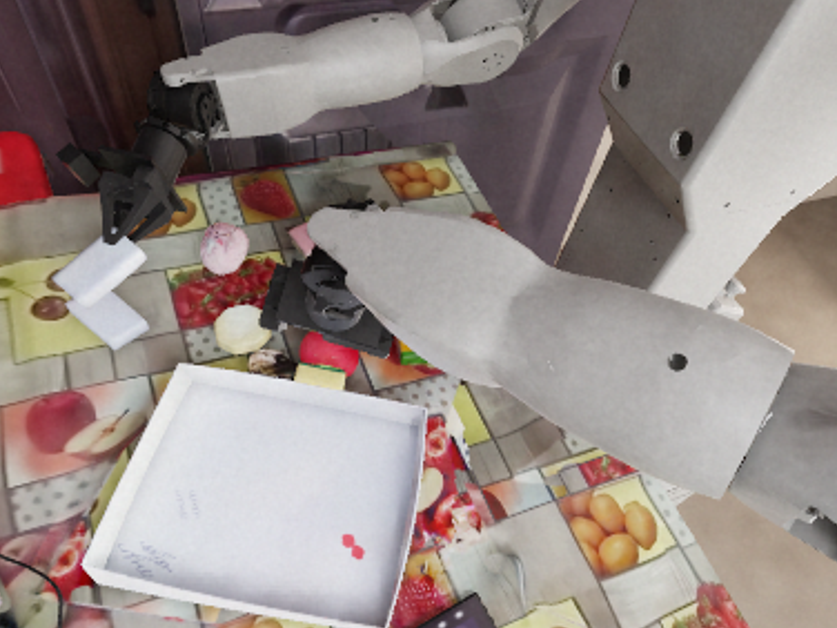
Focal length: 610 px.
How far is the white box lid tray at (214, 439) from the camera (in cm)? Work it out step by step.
Actual span ≈ 31.5 cm
Edges: (127, 469), (413, 524)
Span in the image = √((413 − 127)² + (524 − 469)²) = 291 px
Depth = focal length × actual span / span in the image = 610 × 31.5 / 291 = 66.0 cm
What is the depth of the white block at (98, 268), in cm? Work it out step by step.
Actual span ≈ 9.0 cm
Edges: (69, 294), (131, 241)
Span in the image = √((131 − 69)² + (294 − 241)²) = 82 px
Depth = focal length × actual span / span in the image = 610 × 9.0 / 82 = 67.0 cm
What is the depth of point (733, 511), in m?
1.63
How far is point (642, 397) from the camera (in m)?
0.33
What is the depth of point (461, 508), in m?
0.71
